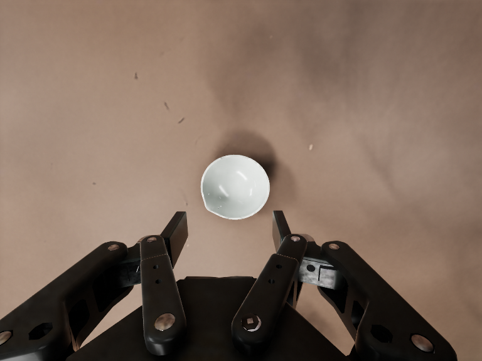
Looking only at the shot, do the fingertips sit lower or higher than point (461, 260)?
higher
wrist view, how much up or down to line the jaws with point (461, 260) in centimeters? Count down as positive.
8.9
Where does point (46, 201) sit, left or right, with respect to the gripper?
left
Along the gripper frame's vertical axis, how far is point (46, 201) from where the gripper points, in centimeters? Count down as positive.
1.6
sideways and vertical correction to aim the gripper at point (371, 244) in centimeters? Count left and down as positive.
-16.1, 6.9
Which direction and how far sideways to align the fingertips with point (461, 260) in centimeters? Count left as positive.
-27.1
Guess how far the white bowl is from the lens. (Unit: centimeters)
23.2
